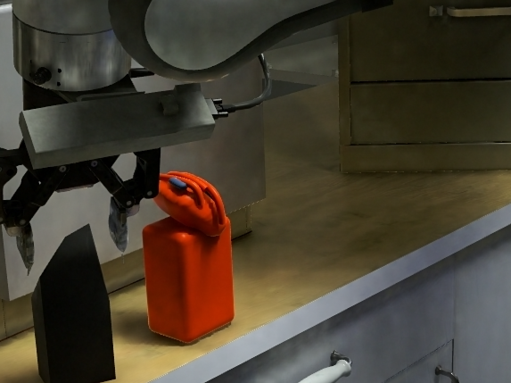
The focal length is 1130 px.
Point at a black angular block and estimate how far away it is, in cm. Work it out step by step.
Pixel: (68, 276)
Endpoints: (32, 310), (109, 302)
Apparent size = sqrt((109 - 32)^2 + (310 - 302)^2) = 77 px
Actual size ≈ 6.9 cm
Distance = focal length * actual size / apparent size = 1130 * 6.9 / 77 = 101.3 cm
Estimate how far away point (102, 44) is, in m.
0.802
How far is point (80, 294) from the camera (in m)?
0.956
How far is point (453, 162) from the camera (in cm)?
153.5
